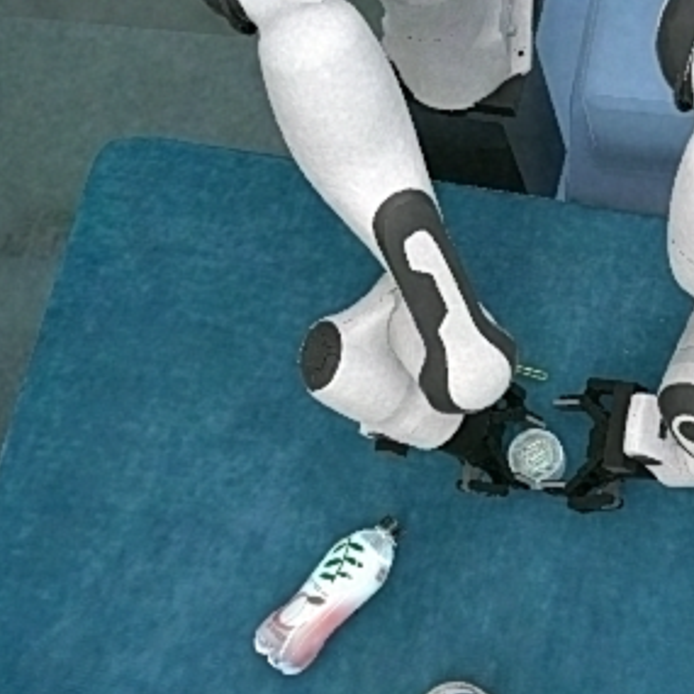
Q1. Based on this photo, what's the distance between the point at (x=558, y=573) and the point at (x=315, y=130) in meters? Number only.
A1. 0.65

Q2. Distance of the point at (x=534, y=71) from the lens in meters? Number only.
A2. 2.17

Q3. How long would a straight line from the point at (x=213, y=101) to the point at (x=317, y=32) be in meters? Number only.
A3. 1.66

